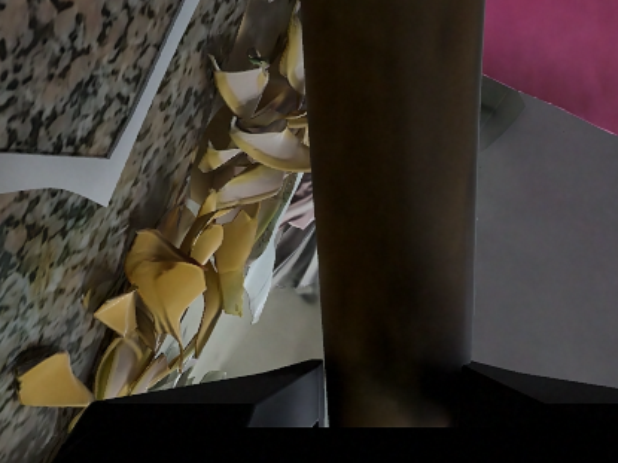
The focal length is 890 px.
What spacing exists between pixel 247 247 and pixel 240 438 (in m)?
0.396

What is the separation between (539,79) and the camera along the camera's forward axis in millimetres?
1054

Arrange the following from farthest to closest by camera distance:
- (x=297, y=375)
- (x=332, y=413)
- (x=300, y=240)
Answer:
(x=300, y=240) → (x=332, y=413) → (x=297, y=375)

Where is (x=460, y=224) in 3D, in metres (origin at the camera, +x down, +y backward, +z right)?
(-0.001, -0.128, 0.022)

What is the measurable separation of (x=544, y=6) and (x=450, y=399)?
0.968 metres

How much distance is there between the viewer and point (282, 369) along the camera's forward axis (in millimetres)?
142

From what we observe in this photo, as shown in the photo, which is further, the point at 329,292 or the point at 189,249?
the point at 189,249

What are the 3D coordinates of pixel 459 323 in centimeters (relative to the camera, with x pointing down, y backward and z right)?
(1.5, -14.1, 2.4)

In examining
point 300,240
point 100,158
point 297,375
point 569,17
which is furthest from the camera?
point 569,17

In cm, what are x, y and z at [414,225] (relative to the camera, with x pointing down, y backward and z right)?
(-0.1, -12.4, 1.5)

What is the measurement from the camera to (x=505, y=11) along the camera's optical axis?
1112 mm

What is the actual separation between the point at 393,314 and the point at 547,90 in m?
0.960

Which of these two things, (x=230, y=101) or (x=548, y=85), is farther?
(x=548, y=85)

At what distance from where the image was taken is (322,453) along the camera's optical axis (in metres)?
0.088

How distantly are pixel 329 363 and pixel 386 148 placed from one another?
51 mm

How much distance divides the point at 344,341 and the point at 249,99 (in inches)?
11.25

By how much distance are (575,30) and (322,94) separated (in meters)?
0.944

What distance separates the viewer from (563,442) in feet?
0.285

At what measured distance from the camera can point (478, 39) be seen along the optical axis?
0.364 feet

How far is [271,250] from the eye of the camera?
703 mm

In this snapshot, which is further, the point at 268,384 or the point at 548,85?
the point at 548,85

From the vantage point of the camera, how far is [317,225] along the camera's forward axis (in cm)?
13.4

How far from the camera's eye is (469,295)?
0.141 meters
